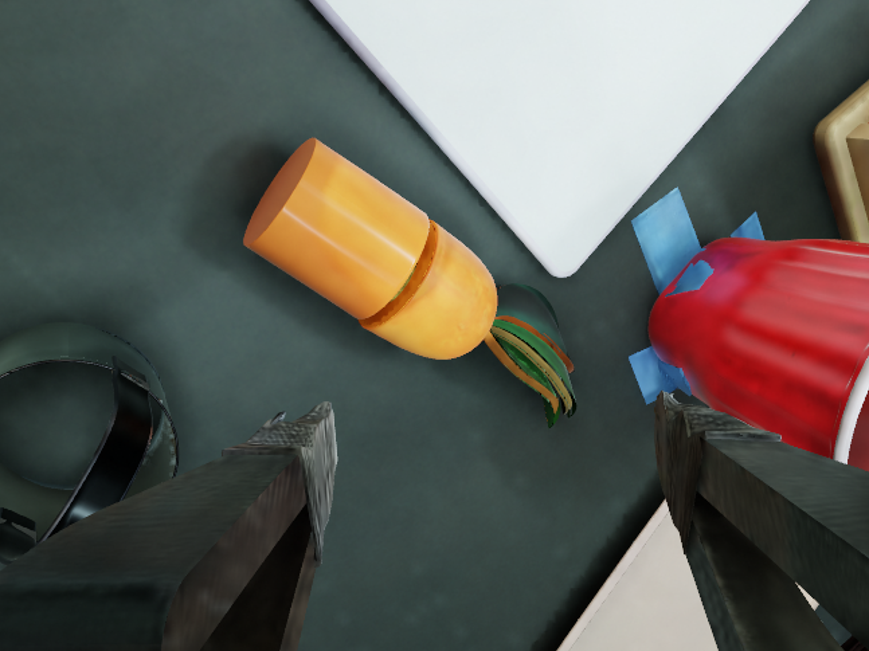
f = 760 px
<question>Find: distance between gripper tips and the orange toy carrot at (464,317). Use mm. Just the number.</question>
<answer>87</answer>
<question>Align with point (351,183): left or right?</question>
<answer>left</answer>
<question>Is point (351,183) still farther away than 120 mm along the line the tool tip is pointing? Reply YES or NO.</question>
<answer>NO.</answer>
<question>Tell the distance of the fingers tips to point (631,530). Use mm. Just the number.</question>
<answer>225</answer>
